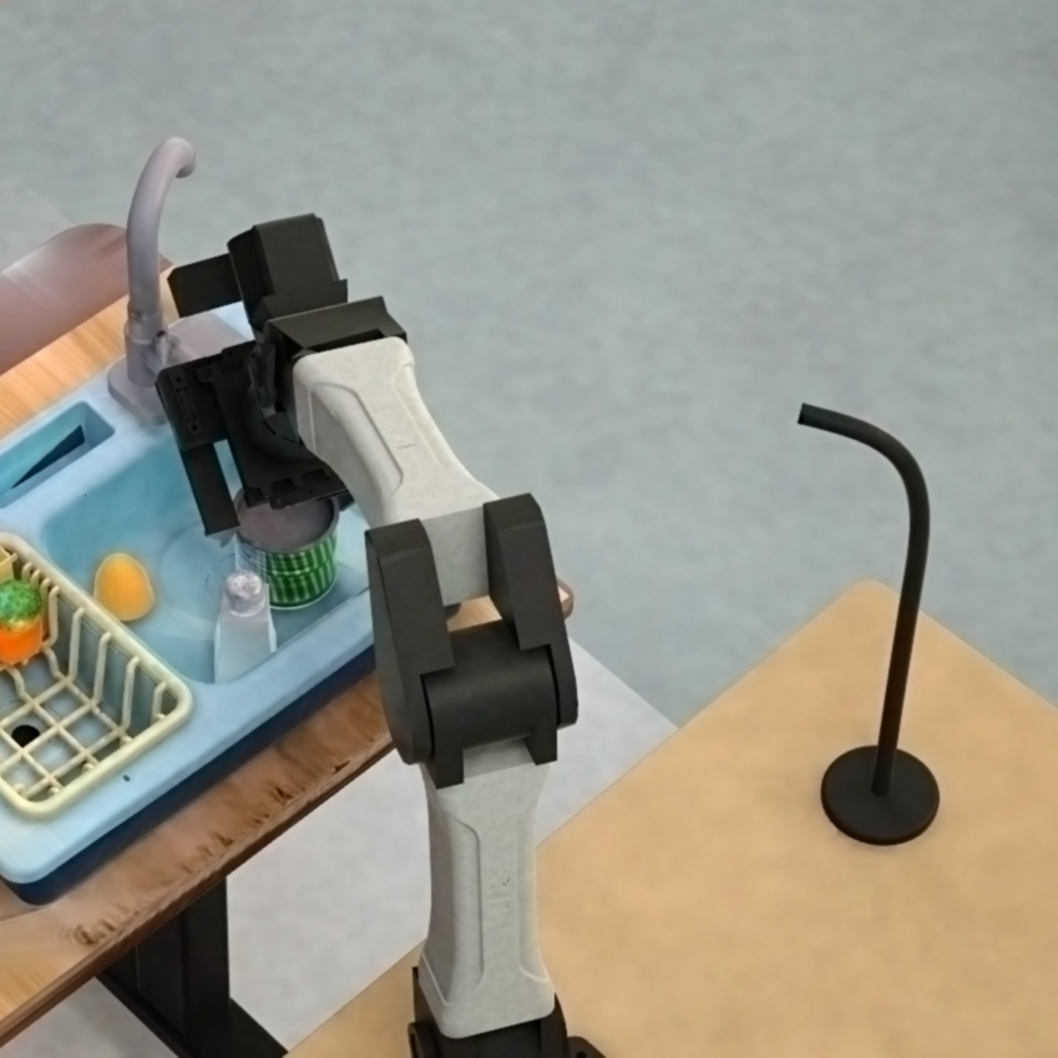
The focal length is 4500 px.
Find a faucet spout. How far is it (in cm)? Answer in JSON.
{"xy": [171, 151], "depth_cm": 270.4}
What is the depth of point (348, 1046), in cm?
262.9
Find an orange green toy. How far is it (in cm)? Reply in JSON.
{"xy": [23, 627], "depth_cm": 266.8}
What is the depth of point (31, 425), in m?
2.776
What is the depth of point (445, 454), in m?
2.356
